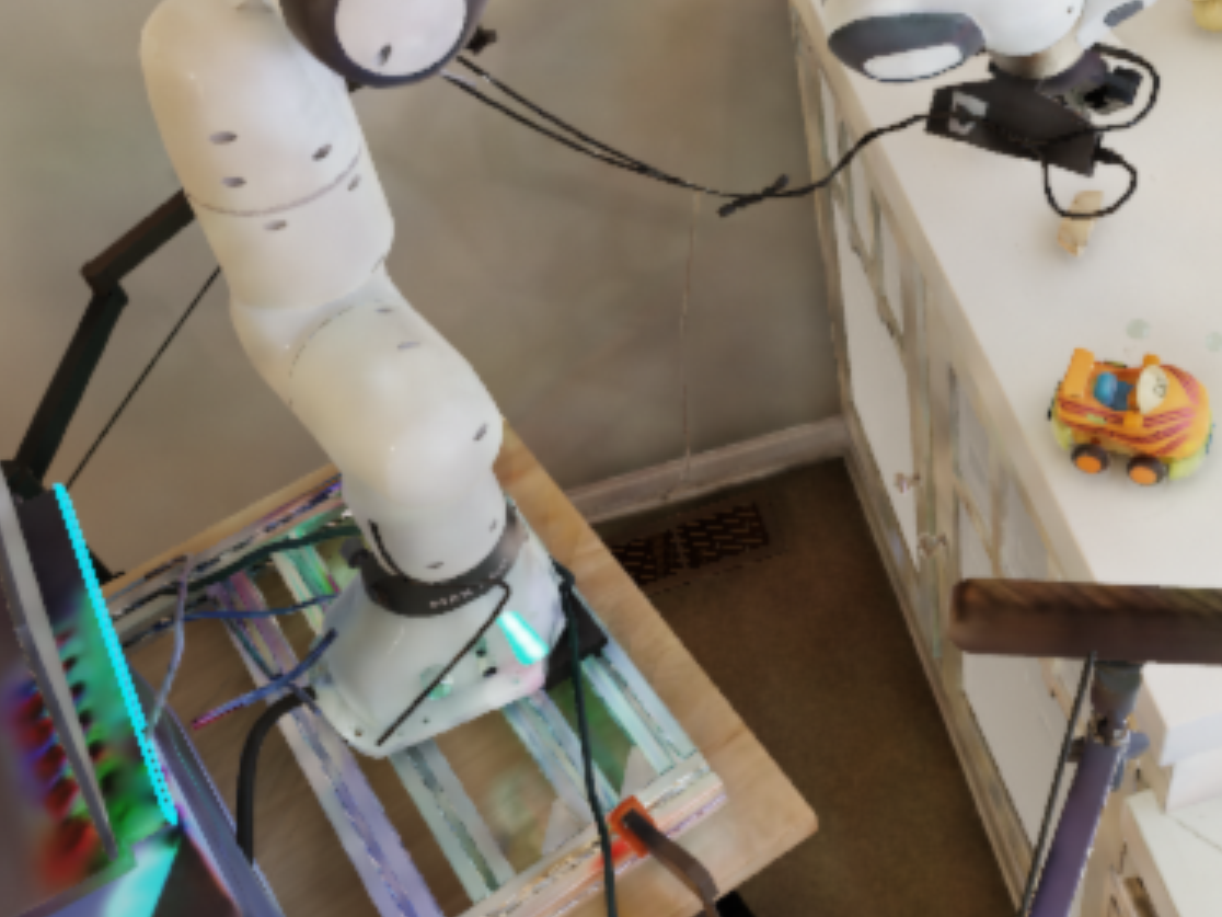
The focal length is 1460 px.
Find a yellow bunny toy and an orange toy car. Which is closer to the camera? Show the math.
Yellow bunny toy: at (1210, 11), depth ≈ 143.3 cm
Orange toy car: at (1118, 419), depth ≈ 111.7 cm
Compare the depths: 111.7 < 143.3
Closer: orange toy car
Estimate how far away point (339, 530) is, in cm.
137.0
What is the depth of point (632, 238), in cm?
209.0
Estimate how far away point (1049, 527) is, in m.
1.18
